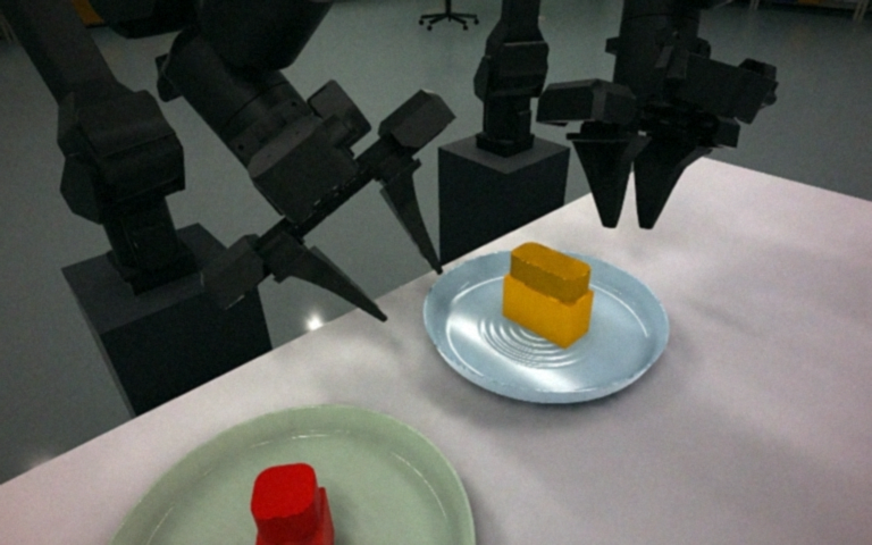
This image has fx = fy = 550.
width across the yellow block at [564, 295] (inches): 2.8
